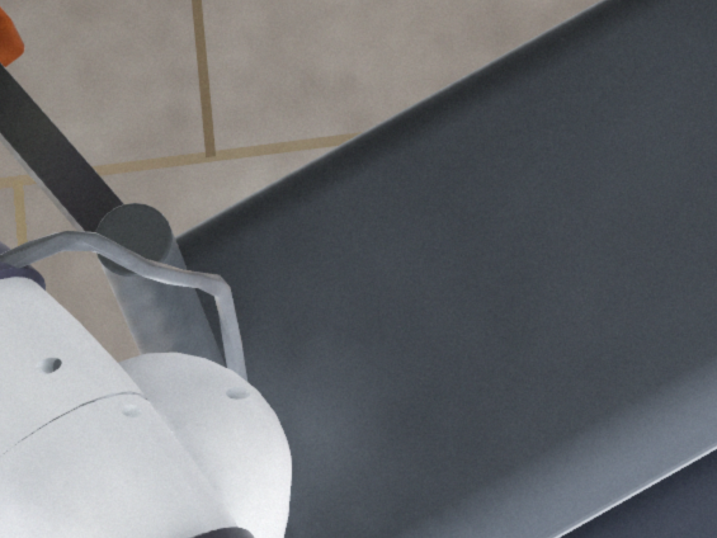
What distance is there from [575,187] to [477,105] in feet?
0.212

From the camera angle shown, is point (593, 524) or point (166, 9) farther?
point (166, 9)

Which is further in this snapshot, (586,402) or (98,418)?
(586,402)

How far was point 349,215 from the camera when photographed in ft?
7.948

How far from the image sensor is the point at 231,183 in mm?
3465

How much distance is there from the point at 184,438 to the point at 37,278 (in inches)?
3.39

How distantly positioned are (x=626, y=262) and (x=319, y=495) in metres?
0.185

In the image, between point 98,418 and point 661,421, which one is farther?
point 661,421

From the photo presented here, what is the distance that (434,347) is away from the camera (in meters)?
2.394

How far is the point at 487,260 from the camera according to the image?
2407mm

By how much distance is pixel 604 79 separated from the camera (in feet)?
7.985

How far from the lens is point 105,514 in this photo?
5.914 feet

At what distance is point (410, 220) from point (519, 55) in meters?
0.102

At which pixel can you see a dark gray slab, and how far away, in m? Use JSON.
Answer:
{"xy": [668, 119], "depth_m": 2.423}

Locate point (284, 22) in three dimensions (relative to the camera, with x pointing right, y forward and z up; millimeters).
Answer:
(-51, 3505, 172)

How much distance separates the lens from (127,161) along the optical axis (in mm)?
3479

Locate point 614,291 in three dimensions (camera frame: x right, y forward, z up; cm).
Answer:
(12.2, 239.4, -1.1)

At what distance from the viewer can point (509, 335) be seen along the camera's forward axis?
239.2cm
